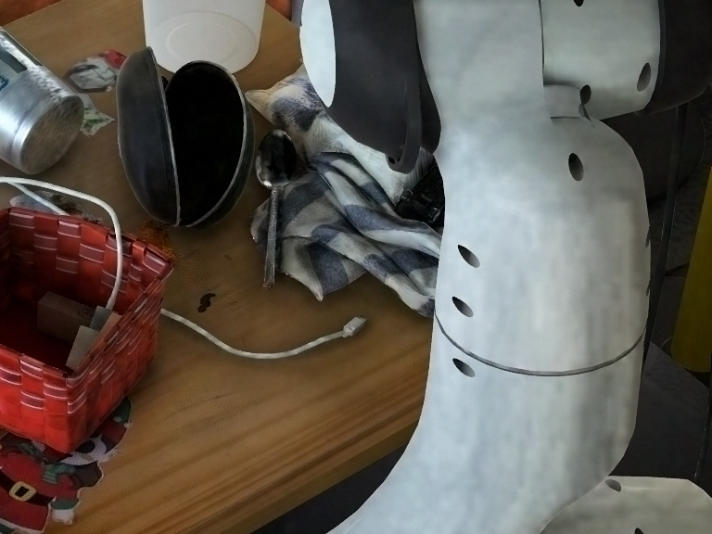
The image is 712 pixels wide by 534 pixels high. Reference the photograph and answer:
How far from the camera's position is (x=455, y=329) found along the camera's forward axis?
55.69 inches

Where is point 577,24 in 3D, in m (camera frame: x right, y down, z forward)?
(0.110, -0.121, 1.391)

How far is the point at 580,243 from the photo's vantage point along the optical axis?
1.37m

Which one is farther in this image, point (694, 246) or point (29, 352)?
point (694, 246)

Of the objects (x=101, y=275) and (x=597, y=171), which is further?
(x=101, y=275)

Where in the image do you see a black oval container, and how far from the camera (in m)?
[208, 111], 2.069 m

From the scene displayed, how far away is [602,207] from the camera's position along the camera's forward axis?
4.475 ft

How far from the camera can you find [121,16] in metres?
2.17

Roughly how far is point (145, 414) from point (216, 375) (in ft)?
0.20

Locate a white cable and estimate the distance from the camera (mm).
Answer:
(120, 254), 1844 mm

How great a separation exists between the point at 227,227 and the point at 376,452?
0.645 ft

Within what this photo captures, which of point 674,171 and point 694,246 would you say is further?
point 694,246

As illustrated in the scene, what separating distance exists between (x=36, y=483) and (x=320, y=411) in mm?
198

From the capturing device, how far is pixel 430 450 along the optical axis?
57.79 inches

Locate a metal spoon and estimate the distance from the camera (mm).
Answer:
(284, 157), 2035 mm

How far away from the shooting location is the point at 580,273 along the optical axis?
1373 mm

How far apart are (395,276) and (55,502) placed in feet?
0.98

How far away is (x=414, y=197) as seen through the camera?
1.96m

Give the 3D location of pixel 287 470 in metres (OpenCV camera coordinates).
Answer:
(-0.044, 0.132, 1.819)

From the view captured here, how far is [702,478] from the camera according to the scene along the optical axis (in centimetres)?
258.2
